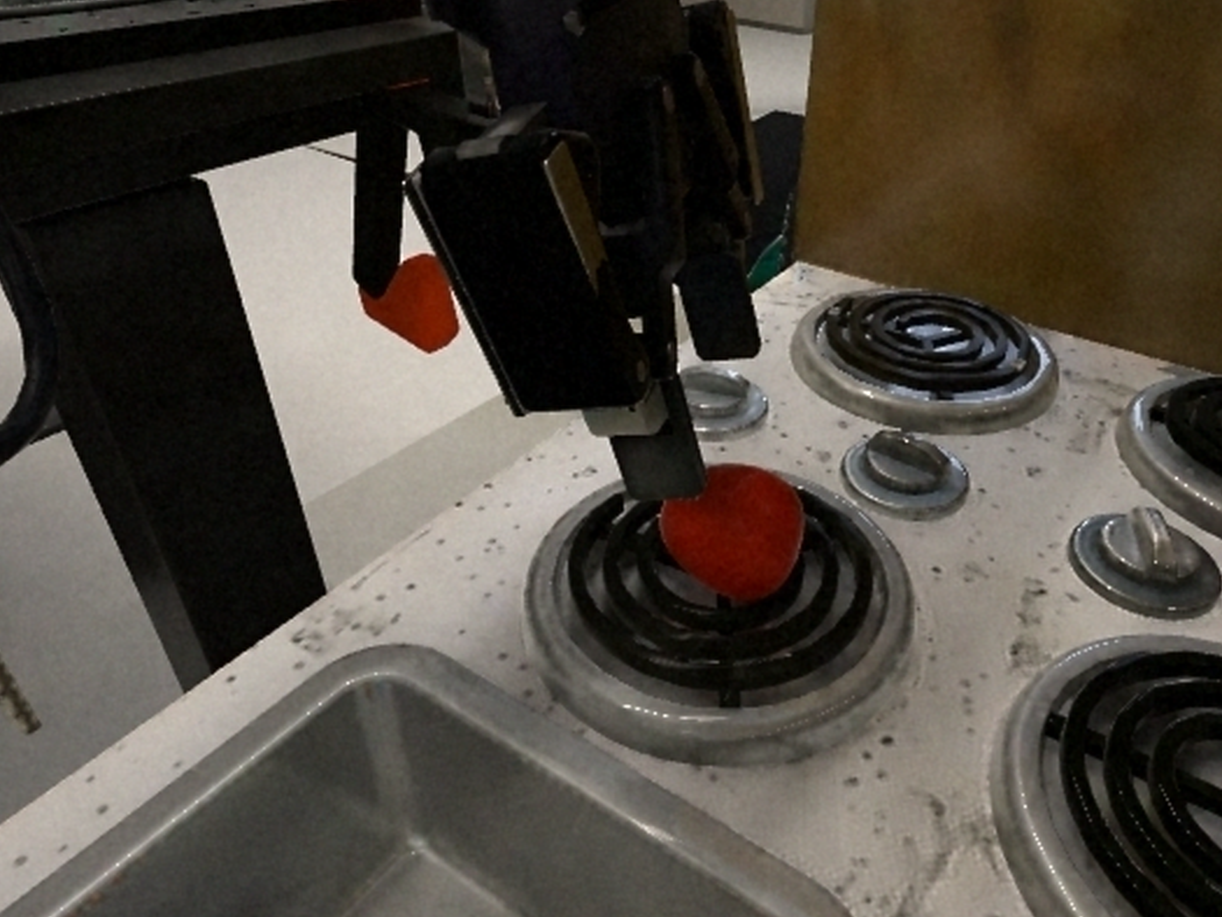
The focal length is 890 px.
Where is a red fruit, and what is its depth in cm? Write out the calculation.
Position in the image: (762, 524)
Opposite edges: (690, 574), (784, 480)
Size in the image = sqrt((784 - 690)^2 + (574 - 480)^2) = 133 px
Real size ≈ 4.3 cm
Depth = focal length * real size / size in the image = 890 * 4.3 / 133 = 28.8 cm
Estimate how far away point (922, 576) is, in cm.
32.5
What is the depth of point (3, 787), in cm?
84.8
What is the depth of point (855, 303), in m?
0.495
